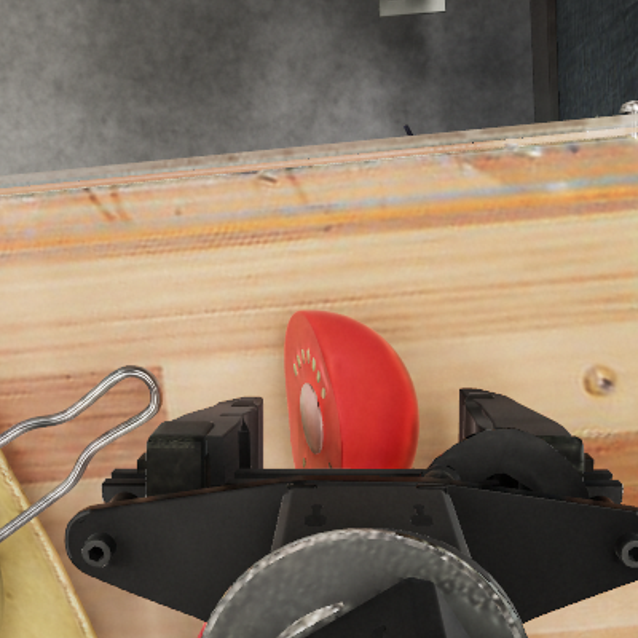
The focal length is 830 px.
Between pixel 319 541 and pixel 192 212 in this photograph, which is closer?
pixel 319 541

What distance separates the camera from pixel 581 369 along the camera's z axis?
0.751 feet

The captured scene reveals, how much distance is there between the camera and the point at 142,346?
0.762ft

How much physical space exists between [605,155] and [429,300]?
6.0 centimetres

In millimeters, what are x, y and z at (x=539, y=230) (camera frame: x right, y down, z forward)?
(60, -24, 224)

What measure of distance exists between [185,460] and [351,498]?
0.120 ft

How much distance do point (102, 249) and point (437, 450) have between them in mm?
108

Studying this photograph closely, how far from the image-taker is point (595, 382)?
22.9 cm

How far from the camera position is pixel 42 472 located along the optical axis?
0.783 ft

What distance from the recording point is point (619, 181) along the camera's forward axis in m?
0.22

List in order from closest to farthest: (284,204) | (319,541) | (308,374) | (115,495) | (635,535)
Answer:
(319,541), (635,535), (115,495), (308,374), (284,204)

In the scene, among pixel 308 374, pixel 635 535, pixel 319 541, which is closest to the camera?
pixel 319 541

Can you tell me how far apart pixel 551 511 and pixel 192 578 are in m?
0.06

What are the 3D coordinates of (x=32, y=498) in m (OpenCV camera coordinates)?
(-0.083, 0.052, 0.240)

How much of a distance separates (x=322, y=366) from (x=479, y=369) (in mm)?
59

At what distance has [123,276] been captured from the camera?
230 mm

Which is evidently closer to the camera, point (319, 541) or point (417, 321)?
point (319, 541)

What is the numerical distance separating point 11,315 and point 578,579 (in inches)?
6.51

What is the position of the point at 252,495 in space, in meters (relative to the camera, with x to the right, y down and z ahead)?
(-0.011, 0.030, 0.141)

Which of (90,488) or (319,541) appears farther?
(90,488)

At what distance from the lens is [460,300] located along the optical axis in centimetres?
22.7

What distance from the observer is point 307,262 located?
0.23 metres

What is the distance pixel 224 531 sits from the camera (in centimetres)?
14.2
